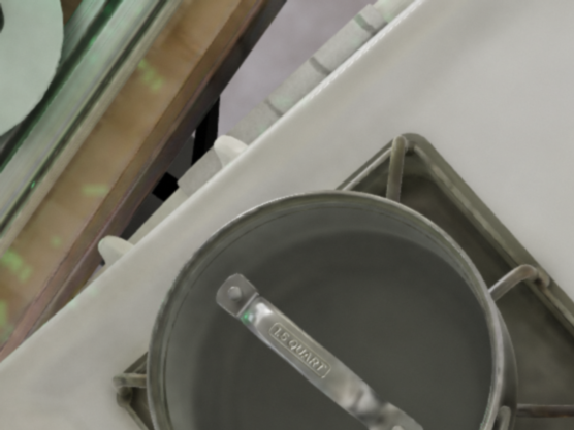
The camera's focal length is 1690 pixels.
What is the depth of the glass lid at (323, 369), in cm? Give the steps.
Real size ≈ 16.9 cm
Opposite edges: (146, 369), (503, 369)
Size in the image = 503 - 146 = 357 px
Depth = focal length · real size / size in the image = 1690 · 16.9 / 357 = 80.0 cm
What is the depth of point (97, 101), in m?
1.08
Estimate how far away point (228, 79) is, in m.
1.13
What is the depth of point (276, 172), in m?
0.93
